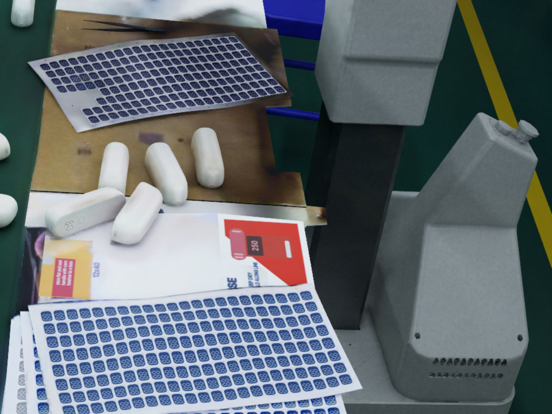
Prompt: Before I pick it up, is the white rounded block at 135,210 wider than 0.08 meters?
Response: No

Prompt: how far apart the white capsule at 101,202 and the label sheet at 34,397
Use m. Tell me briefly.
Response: Looks like 0.32 meters.

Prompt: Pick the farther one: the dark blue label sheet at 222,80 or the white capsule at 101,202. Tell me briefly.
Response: My answer is the dark blue label sheet.

